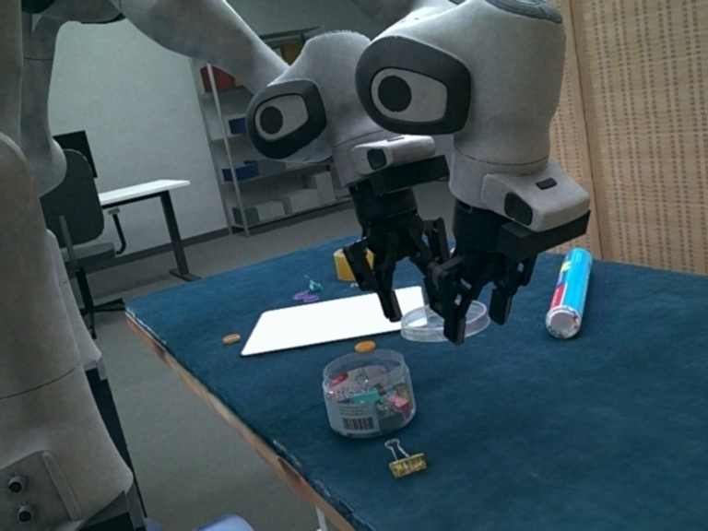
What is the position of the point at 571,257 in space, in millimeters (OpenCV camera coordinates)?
(354, -13, 1161)

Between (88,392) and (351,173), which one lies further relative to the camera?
(351,173)

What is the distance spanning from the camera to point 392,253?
83.1 centimetres

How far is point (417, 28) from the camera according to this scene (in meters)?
0.61

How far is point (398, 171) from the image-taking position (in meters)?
0.77

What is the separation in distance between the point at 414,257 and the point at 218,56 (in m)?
0.38

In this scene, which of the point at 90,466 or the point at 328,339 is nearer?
the point at 90,466

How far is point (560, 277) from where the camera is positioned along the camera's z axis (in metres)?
1.09

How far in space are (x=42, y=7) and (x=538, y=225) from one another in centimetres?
70.6

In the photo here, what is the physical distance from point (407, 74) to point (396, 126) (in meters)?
0.05

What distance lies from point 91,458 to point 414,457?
1.035 feet

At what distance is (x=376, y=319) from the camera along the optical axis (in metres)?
1.17

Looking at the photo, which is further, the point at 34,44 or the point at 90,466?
the point at 34,44

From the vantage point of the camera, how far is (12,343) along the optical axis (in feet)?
2.11

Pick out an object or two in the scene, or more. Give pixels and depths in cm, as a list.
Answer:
- yellow binder clip [403, 466]: 69.5 cm
- whiteboard [291, 334]: 117.6 cm

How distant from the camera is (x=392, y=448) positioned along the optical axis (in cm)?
73.3

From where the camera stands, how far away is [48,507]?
0.67 meters

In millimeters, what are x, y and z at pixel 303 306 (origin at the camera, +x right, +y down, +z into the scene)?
(-93, 76, 1322)
